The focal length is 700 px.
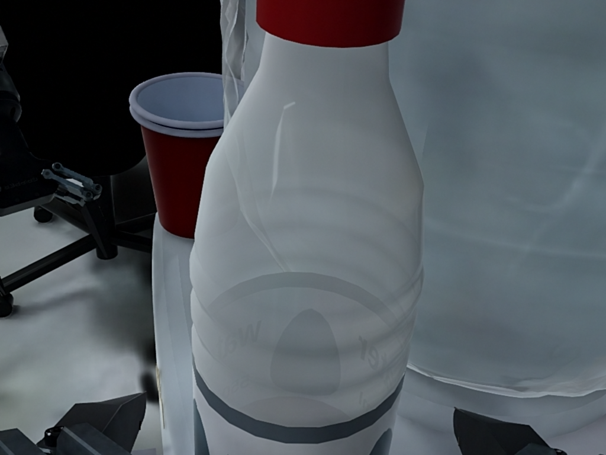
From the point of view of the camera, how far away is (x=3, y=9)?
3.444 feet

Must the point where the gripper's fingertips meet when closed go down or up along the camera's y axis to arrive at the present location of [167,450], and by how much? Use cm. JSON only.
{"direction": "down", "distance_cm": 5.7}

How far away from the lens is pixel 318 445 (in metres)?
0.18

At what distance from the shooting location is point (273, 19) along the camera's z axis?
143 mm

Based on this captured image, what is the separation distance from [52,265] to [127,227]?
7.77 inches

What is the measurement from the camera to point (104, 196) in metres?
1.59

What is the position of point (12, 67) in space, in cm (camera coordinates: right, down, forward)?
(-46.6, -25.7, 112.7)

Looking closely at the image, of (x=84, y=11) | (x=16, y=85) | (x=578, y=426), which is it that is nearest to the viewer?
(x=578, y=426)

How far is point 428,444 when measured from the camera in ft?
1.02

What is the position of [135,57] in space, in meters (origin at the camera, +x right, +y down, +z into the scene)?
(-0.277, -0.281, 1.164)

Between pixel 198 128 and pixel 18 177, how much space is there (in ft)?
1.31

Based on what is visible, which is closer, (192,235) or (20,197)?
(192,235)

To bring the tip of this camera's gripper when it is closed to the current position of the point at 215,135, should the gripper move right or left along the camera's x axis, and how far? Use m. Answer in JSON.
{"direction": "left", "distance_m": 0.046}

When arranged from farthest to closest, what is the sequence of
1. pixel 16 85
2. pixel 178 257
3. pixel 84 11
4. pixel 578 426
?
pixel 16 85 > pixel 84 11 > pixel 178 257 > pixel 578 426

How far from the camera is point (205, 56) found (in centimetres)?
123.6

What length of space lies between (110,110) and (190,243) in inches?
34.78

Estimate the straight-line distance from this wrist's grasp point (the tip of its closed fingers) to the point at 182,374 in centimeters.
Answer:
12.5

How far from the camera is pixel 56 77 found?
45.72 inches

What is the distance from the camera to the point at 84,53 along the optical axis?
3.725 ft

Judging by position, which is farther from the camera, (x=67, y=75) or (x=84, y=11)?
(x=67, y=75)

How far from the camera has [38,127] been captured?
122.9 centimetres

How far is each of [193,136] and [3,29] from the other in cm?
84.4

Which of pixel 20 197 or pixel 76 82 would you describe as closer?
pixel 20 197

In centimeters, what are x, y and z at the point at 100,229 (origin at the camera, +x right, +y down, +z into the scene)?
(-20.9, 0.2, 72.6)

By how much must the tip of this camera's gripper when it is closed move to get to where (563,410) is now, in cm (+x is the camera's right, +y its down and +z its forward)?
(11.7, 2.6, 8.5)

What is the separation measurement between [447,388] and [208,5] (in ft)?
3.19

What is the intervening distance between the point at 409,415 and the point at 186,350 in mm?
114
